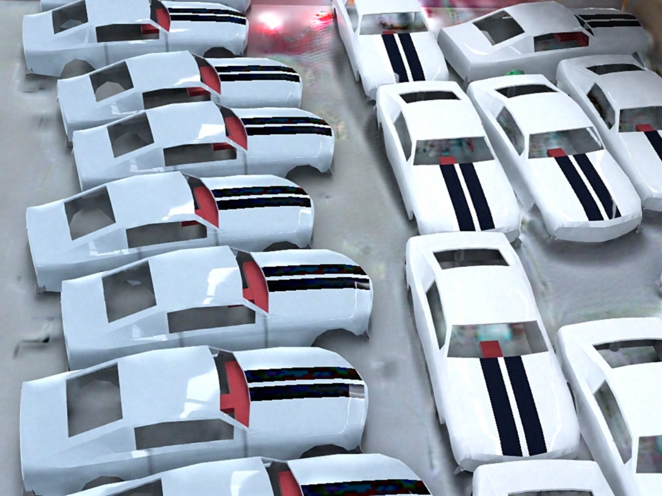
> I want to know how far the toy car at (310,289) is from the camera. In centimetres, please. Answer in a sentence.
Seen from the camera, the toy car at (310,289) lies at a depth of 48.2 cm.
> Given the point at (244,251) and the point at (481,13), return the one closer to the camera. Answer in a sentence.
Of the two, the point at (244,251) and the point at (481,13), the one nearest the camera is the point at (244,251).
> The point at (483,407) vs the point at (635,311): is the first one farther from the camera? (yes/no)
no
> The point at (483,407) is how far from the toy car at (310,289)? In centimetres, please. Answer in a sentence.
The direct distance between the toy car at (310,289) and the point at (483,407) works out to 9.4 cm.
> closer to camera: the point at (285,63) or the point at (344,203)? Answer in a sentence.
Depth-wise, of the point at (285,63) and the point at (344,203), the nearer is the point at (344,203).
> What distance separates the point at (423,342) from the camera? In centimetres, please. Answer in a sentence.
The camera depth at the point at (423,342) is 47.6 cm.
